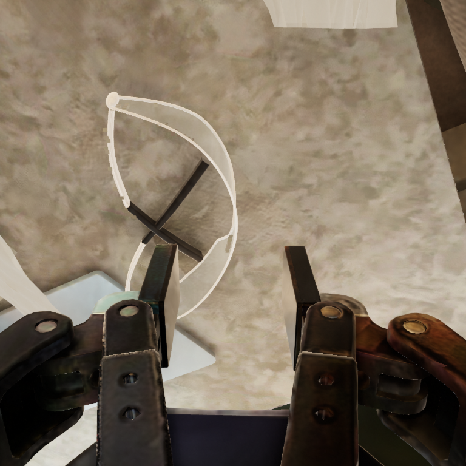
Going by the picture from the wrist, should the gripper shift up or shift down to point at the eyewear at pixel 172,114? Up.
Find the left/right offset of the eyewear at pixel 172,114 relative to the tips of the gripper. Answer in metres. 0.03 meters left.
State the lateral offset of the point at 278,339 with respect to the gripper tips. Answer in metres. 0.03 meters right.
Gripper needs to go left or right to reach the point at 44,234? Left.
